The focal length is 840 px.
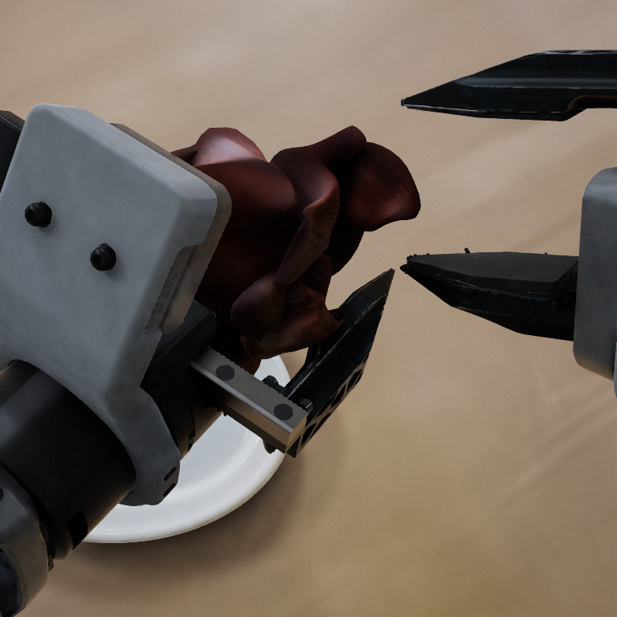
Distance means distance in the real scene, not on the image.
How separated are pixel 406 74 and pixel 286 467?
225 millimetres

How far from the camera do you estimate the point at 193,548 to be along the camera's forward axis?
0.38 meters

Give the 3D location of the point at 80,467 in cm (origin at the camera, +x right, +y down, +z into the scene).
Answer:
(-5.8, 4.0, 21.3)

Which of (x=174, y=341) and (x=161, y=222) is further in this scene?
(x=174, y=341)

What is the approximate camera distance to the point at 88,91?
18.67 inches

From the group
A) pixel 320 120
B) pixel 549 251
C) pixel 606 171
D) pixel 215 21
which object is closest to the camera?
pixel 606 171

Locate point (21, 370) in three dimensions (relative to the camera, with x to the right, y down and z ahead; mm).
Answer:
(-76, 16, 223)

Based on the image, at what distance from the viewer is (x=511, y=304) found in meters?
0.24

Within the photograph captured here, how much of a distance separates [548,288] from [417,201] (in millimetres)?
57

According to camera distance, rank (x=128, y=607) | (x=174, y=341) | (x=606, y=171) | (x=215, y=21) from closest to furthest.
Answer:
(x=606, y=171), (x=174, y=341), (x=128, y=607), (x=215, y=21)

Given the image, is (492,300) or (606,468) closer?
(492,300)

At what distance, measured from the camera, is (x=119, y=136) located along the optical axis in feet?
0.62

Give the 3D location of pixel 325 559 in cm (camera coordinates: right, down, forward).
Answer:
(0.8, 11.1, 37.3)

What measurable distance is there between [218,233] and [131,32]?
0.33 meters

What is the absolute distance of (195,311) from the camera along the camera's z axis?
0.762 ft

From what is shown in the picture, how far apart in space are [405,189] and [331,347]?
0.06m

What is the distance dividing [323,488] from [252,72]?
0.767 feet

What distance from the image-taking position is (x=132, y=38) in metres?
0.49

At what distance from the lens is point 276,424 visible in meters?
0.23

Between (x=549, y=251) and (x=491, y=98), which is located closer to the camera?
(x=491, y=98)

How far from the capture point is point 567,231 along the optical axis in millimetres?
422

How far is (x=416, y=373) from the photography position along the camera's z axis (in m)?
0.40

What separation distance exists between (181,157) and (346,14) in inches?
9.62
